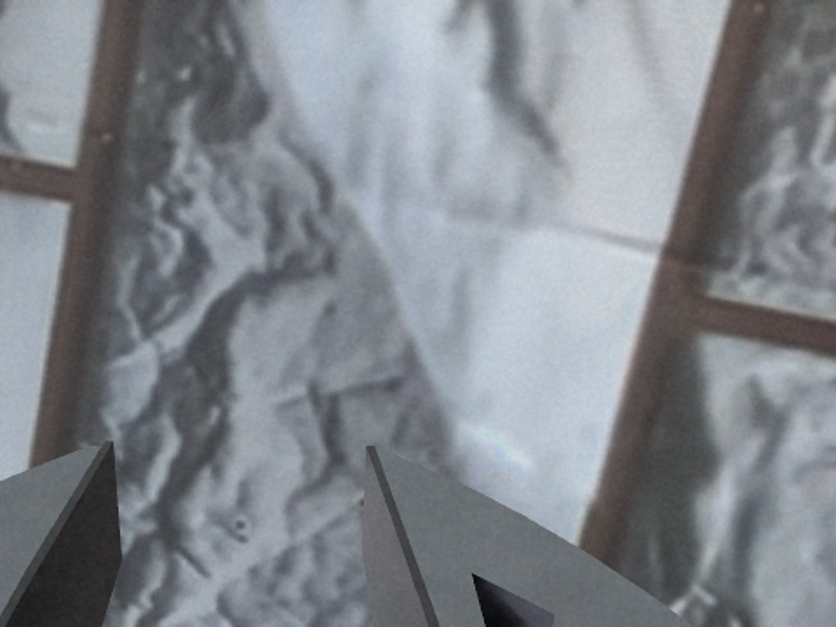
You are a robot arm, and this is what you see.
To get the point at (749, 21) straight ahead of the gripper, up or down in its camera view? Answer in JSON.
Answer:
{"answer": "up"}
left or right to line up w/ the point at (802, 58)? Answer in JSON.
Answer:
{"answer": "right"}
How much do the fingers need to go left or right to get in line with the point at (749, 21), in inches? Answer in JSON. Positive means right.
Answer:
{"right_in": 2.9}
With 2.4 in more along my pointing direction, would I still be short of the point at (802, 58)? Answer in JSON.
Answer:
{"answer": true}
